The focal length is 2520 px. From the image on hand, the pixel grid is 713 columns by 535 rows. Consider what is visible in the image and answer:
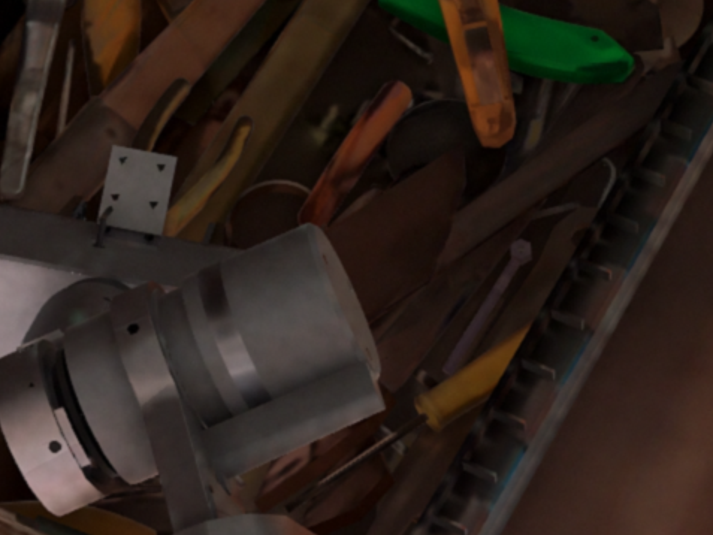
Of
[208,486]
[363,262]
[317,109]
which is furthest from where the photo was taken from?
[317,109]

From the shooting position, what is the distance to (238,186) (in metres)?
1.201

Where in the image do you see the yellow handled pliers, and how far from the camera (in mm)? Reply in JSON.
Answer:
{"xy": [215, 180], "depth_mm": 1190}

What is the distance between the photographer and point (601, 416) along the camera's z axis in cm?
115.8

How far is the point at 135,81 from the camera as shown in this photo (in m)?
1.212

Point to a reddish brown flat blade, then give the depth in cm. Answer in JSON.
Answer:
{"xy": [393, 233], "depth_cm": 116.1}

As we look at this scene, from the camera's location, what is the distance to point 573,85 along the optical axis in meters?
1.231

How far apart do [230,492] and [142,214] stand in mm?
250

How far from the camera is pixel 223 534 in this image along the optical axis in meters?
0.763

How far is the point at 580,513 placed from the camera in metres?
1.133

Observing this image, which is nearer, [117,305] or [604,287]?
[117,305]

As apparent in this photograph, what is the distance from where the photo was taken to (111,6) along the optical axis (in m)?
1.259

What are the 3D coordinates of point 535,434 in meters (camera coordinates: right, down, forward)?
(0.071, 0.066, 1.000)

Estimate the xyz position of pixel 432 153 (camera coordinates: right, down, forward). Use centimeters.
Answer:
(3.6, -5.4, 119.9)

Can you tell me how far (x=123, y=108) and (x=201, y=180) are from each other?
5.4cm

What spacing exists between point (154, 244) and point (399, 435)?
0.166 metres

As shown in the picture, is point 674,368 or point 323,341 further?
point 674,368

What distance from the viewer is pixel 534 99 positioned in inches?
48.47

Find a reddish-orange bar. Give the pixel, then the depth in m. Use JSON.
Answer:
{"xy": [332, 190], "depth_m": 1.197}

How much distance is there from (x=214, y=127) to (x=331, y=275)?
432mm
